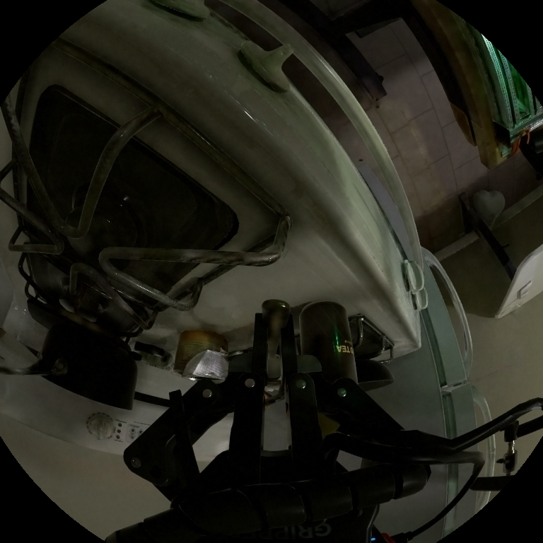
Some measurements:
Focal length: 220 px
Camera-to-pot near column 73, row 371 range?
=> 16.3cm.
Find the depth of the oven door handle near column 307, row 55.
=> 13.5cm.
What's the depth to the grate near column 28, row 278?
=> 15.2cm.
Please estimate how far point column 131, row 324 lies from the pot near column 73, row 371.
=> 15.8cm.
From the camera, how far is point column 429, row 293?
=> 46.4cm.
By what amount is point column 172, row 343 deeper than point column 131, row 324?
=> 5.4cm.
